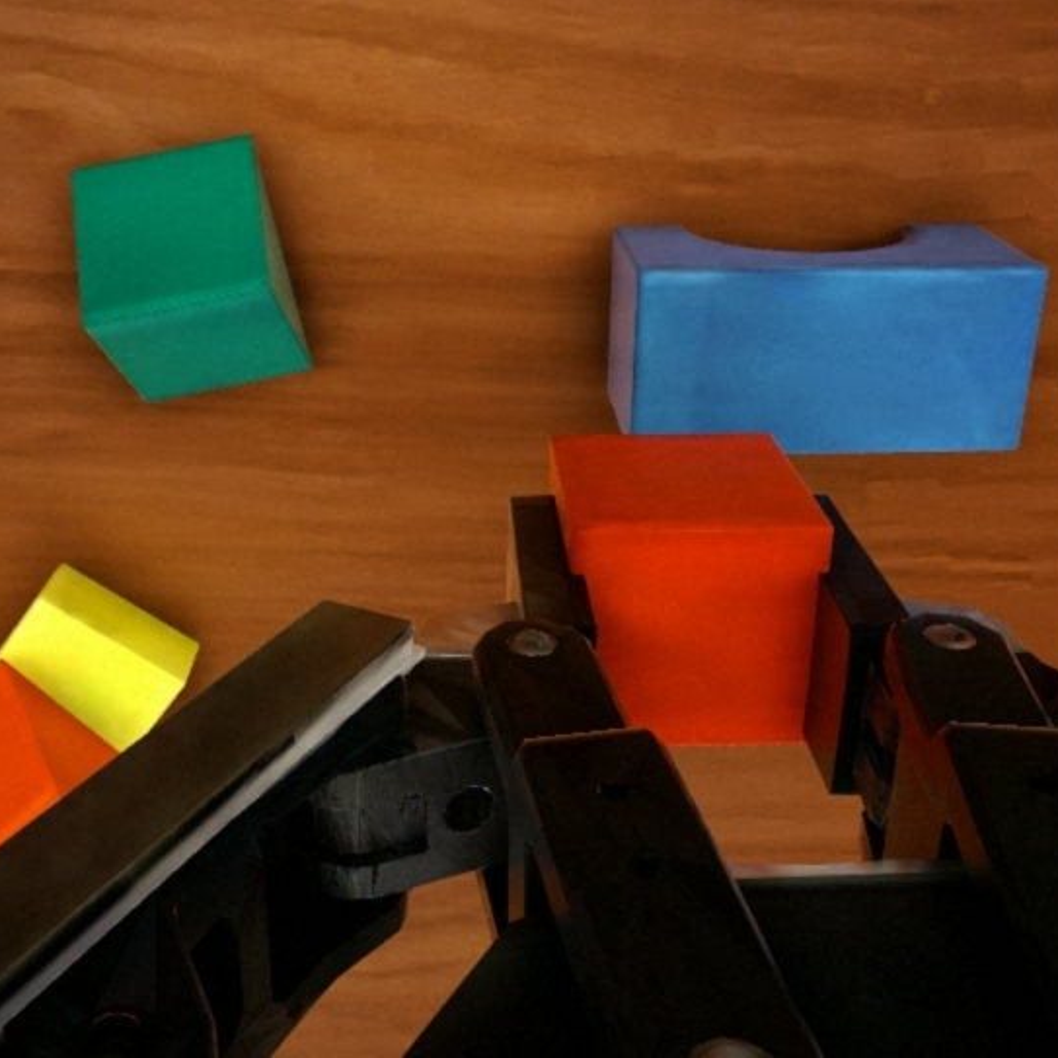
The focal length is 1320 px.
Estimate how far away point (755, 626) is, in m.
0.15
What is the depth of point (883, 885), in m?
0.10
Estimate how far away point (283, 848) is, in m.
0.12
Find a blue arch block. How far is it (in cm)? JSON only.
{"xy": [778, 359], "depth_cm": 19.6}
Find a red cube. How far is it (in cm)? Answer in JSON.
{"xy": [696, 593], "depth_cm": 14.9}
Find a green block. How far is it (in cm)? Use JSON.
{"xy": [166, 301], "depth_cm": 19.8}
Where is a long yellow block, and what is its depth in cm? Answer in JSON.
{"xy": [113, 679], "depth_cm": 23.1}
